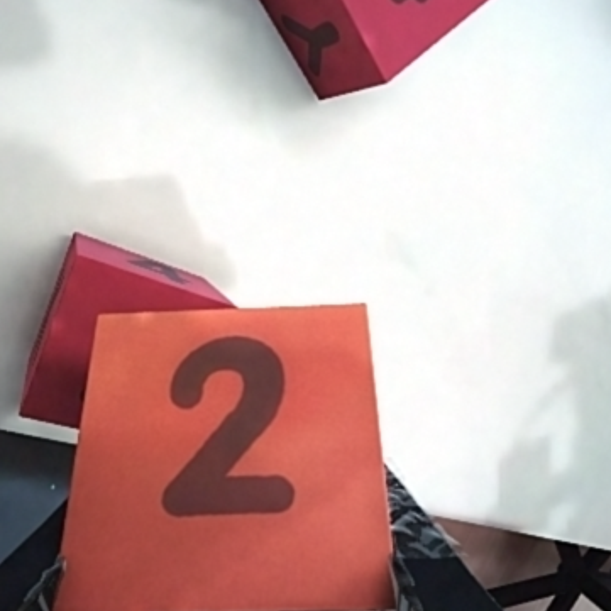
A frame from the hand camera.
How far does the camera sit from the spot at pixel [451, 461]?
28.6 cm
Checking: how far is the spot at pixel [241, 533] from the spot at pixel [92, 319]?
9.1 cm
For my depth test, please say which of the spot at pixel [241, 533] and the spot at pixel [7, 229] is the farther object.
The spot at pixel [7, 229]
Check whether the distance from the camera to the spot at pixel [92, 319] exceeds 10 cm.
Yep
Depth to the spot at pixel [493, 508], please.
30.8 cm
What distance separates the spot at pixel [495, 332] from the camera?
27.7 cm
How far is the spot at pixel [346, 283] from where the picture was taken?
23.6 cm
